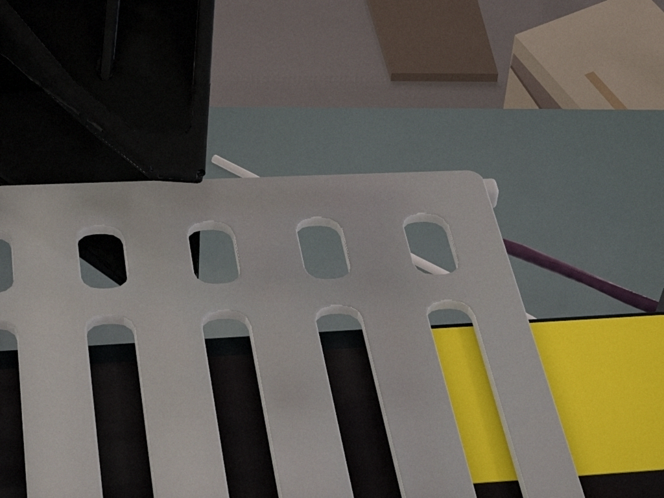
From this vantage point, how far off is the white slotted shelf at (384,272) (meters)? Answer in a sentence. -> From the lens, the white slotted shelf at (384,272) is about 0.482 m away.
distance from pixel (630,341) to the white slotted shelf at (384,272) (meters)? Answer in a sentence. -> A straight line from pixel (630,341) to the white slotted shelf at (384,272) would be 0.058 m long.
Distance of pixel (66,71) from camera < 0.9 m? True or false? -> true
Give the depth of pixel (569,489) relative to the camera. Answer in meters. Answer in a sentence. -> The distance from the camera to pixel (569,489) is 0.438 m.
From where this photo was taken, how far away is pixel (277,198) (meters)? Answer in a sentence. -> The distance from the camera to pixel (277,198) comes out to 0.498 m.
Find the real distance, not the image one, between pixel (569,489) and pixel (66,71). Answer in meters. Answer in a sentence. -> The real-world distance between pixel (569,489) and pixel (66,71) is approximately 0.148 m.
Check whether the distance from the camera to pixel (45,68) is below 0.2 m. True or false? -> false
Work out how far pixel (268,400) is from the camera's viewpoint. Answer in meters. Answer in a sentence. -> The distance from the camera to pixel (268,400) is 0.449 m.
